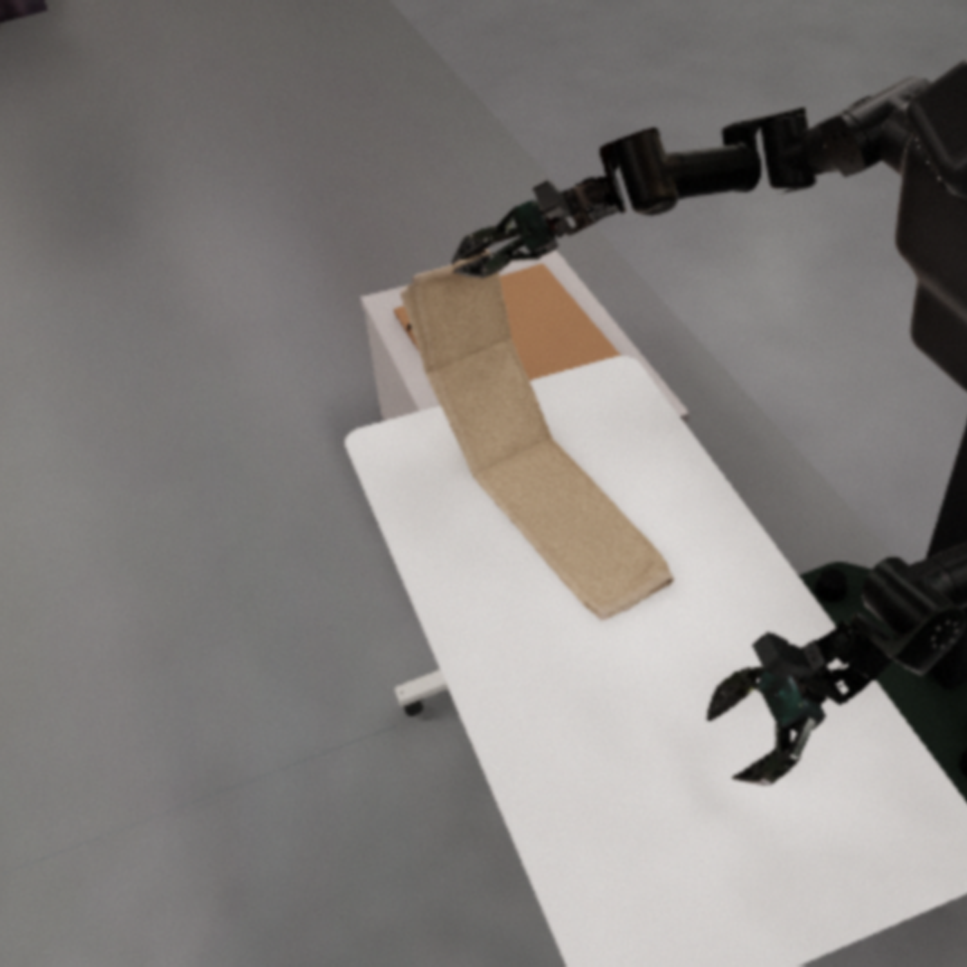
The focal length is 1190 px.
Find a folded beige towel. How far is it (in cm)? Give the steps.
Position in the image: (562, 538)
Opposite edges: (428, 270), (622, 611)
Size in pixels = sqrt((622 - 428)**2 + (611 - 270)**2) = 392 px
True size ~ 65.4 cm
Distance from the camera = focal length * true size / size in pixels = 1190 * 65.4 / 392 = 198.5 cm
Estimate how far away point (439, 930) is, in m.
2.36
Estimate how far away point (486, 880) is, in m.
2.43
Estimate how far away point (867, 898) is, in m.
1.55
